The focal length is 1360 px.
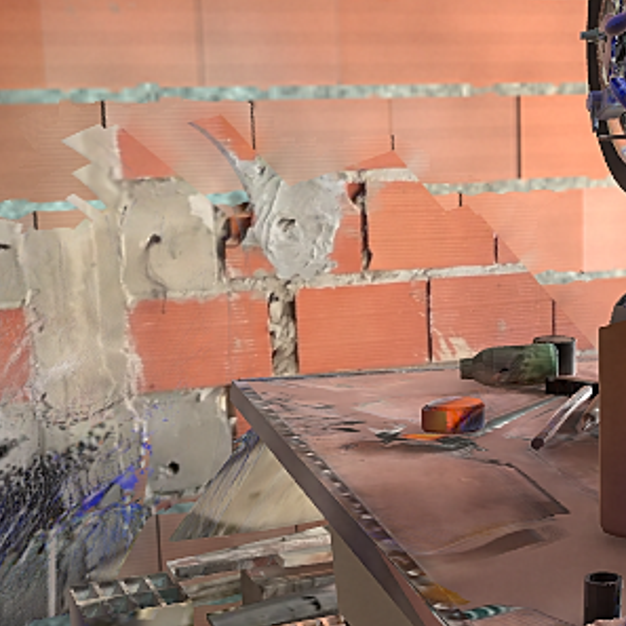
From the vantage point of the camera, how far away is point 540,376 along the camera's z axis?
185.3 centimetres

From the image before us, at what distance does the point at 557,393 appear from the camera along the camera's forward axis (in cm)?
179.5

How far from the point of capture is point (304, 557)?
102.27 inches

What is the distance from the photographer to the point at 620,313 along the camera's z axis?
1150mm

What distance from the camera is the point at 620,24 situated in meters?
1.58

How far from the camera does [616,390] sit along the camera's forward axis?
1155mm

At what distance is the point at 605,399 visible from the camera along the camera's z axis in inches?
45.88

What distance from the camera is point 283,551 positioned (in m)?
2.72
